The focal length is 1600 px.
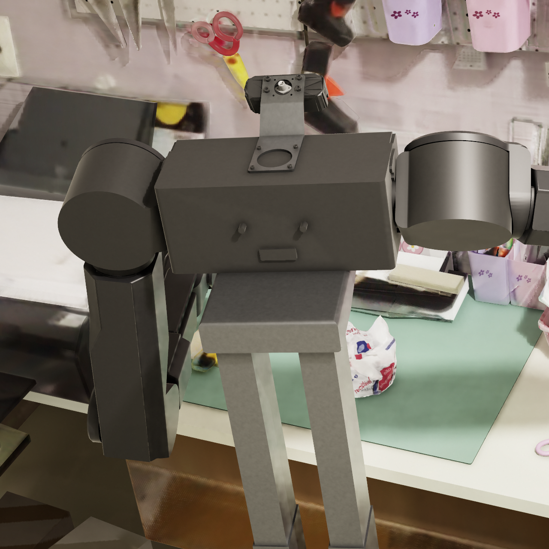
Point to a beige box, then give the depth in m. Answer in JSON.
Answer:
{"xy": [406, 271], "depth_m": 2.596}

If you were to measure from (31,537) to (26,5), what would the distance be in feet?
3.13

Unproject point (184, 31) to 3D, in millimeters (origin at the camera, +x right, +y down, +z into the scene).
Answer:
(-151, -406, 2688)

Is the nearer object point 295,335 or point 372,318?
point 295,335

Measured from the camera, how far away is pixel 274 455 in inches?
74.45

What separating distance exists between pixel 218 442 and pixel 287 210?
2.534 ft

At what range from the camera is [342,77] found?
2.59 m

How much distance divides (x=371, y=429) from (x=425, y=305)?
10.75 inches

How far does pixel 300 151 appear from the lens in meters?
1.81

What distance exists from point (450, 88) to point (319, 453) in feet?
2.79

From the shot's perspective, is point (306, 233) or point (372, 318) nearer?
point (306, 233)

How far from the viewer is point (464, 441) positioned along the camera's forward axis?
2347 mm

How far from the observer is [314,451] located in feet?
7.81

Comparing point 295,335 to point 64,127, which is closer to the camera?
point 295,335

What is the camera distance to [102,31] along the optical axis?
2.77 meters

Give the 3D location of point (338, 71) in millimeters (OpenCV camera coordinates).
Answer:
(103, -327, 2587)

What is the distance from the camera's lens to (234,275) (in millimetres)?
1831

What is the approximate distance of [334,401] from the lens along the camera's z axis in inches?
71.10
